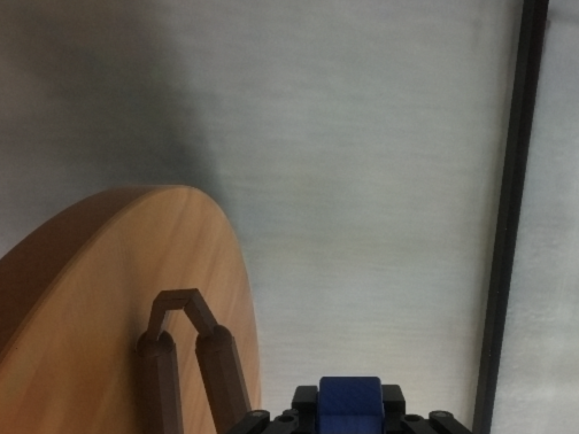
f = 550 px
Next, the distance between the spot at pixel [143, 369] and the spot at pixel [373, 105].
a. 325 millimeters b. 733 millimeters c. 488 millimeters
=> a
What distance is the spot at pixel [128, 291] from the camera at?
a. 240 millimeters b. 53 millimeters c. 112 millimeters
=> a
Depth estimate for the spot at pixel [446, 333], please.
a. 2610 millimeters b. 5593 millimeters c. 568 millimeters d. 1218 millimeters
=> c
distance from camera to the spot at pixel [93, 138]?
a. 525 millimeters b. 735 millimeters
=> a
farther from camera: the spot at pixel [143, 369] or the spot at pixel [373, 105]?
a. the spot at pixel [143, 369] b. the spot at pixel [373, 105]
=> b
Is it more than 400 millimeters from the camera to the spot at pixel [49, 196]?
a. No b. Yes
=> b
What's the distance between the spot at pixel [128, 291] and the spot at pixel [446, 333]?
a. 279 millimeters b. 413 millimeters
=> b
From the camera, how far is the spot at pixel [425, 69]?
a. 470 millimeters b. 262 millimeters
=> a
